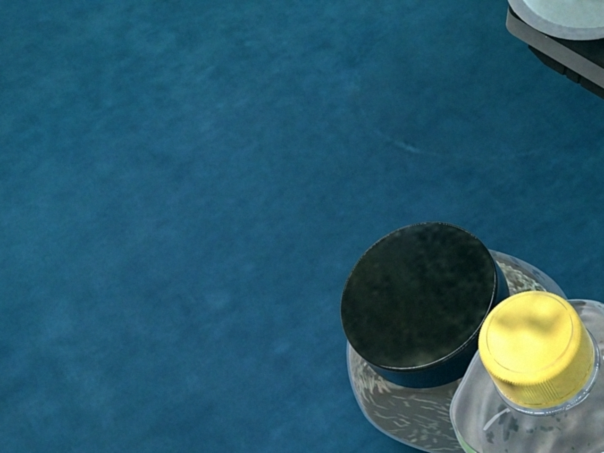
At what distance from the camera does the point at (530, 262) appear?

roughly 28 inches

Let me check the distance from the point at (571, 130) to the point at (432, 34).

roughly 4 inches

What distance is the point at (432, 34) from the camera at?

roughly 32 inches

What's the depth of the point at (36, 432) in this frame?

roughly 30 inches

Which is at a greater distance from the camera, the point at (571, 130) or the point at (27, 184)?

the point at (27, 184)

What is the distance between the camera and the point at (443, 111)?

roughly 31 inches

